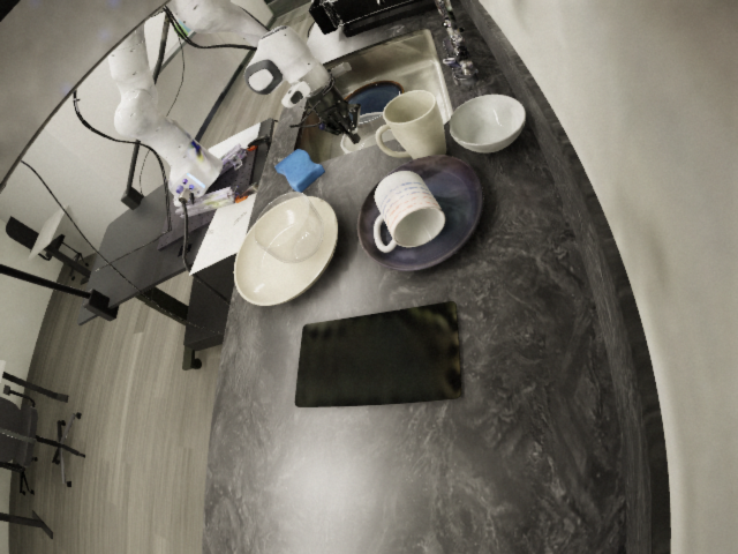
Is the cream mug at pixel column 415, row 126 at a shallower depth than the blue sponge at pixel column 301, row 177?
Yep

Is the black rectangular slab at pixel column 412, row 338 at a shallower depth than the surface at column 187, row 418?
Yep

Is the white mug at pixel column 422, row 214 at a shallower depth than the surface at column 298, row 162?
Yep

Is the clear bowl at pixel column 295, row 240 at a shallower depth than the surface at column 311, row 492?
Nope

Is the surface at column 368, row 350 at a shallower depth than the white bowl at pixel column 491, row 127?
Yep

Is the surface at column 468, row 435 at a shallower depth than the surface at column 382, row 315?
Yep

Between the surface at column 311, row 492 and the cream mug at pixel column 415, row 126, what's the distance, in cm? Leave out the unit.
56.4

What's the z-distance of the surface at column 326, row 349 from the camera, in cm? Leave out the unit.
53.4

